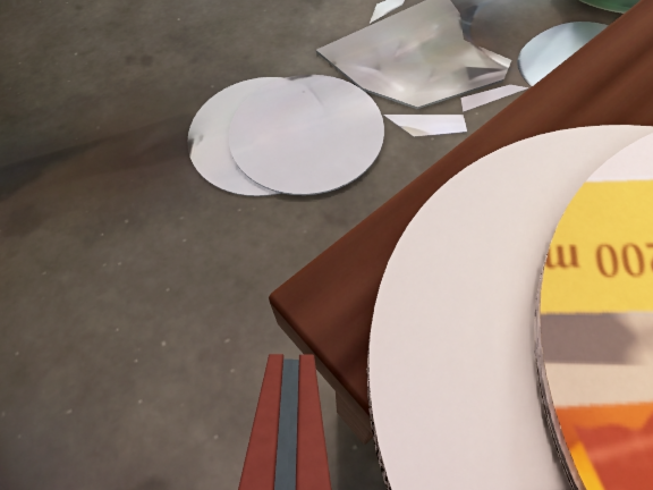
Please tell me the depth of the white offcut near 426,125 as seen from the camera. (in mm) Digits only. 611
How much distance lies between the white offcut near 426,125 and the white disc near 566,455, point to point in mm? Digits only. 531
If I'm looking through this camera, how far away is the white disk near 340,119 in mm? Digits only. 614
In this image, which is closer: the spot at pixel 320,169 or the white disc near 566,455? white disc near 566,455
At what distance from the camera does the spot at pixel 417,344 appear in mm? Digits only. 153
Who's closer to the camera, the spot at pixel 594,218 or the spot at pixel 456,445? spot at pixel 456,445
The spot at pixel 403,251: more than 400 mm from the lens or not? no
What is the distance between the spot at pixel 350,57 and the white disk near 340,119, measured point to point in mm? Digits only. 122
